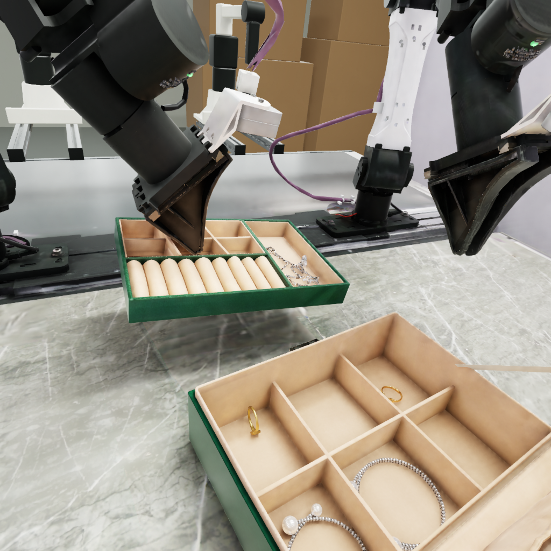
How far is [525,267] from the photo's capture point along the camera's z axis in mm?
666

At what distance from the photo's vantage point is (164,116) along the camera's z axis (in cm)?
33.9

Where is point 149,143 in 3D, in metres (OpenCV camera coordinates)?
(-0.107, -0.112, 0.331)

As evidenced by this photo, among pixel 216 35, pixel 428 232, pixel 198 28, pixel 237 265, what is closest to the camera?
pixel 198 28

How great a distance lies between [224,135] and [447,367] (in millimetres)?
294

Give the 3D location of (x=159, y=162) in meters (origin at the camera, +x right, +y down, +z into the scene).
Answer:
(-0.102, -0.099, 0.343)

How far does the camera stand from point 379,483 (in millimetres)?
307

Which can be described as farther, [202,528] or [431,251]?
[431,251]

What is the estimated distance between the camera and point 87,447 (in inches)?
12.43

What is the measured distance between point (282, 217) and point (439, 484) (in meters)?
0.53

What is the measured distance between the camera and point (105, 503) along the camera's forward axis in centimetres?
28.1

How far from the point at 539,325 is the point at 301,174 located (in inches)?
24.80

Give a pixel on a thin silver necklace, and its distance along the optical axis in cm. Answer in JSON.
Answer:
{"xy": [303, 261], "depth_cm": 44.2}

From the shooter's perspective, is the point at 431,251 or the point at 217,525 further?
the point at 431,251

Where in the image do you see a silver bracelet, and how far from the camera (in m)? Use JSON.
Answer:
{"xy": [412, 468], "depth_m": 0.318}

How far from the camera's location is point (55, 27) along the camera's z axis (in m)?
0.28

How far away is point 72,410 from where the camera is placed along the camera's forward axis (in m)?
0.34

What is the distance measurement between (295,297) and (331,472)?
15.7 centimetres

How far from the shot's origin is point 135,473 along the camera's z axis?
0.990 ft
